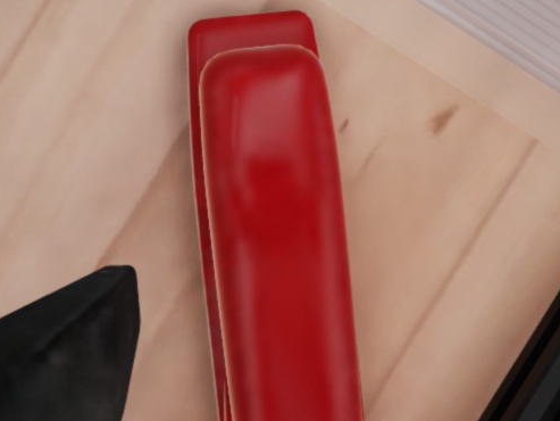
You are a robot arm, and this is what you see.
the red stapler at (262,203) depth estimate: 17.4 centimetres.
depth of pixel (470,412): 24.7 centimetres.
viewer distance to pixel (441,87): 23.5 centimetres.
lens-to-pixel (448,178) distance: 23.9 centimetres.
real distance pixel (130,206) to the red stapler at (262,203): 7.3 centimetres.
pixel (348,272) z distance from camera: 18.4 centimetres.
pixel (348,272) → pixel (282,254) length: 1.8 centimetres.
